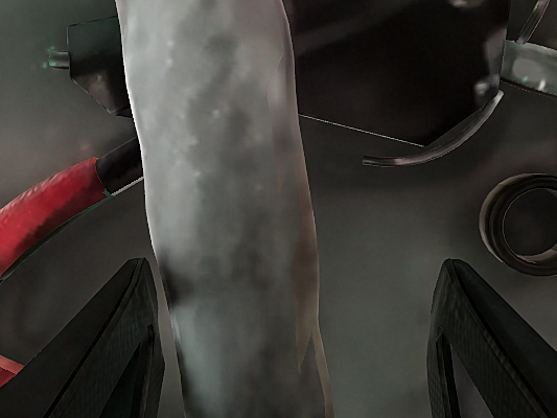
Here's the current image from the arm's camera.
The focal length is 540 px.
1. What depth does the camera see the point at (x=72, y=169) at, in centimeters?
Roughly 17.5 centimeters.
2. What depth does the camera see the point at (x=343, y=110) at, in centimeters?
Roughly 15.5 centimeters.
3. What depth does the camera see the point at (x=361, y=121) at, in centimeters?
Roughly 15.4 centimeters.
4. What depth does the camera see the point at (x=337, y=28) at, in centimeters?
Roughly 15.3 centimeters.
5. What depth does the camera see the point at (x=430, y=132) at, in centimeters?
Roughly 15.2 centimeters.
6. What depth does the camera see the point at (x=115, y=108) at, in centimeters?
Roughly 16.8 centimeters.
